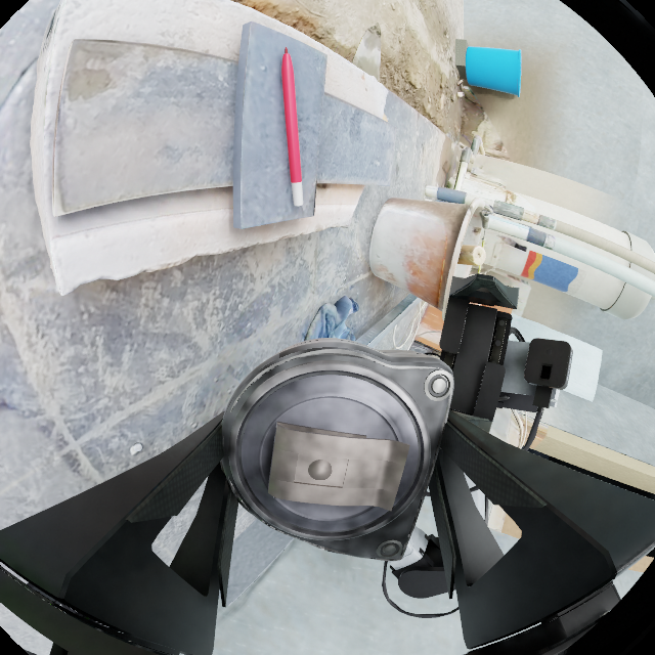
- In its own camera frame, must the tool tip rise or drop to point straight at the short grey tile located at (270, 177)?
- up
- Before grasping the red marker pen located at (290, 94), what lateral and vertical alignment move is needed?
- 25 mm left, 148 mm up
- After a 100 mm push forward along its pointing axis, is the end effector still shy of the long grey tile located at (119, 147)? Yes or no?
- no
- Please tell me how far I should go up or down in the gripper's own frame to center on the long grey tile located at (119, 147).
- 107 mm up
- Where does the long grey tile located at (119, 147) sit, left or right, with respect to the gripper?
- left
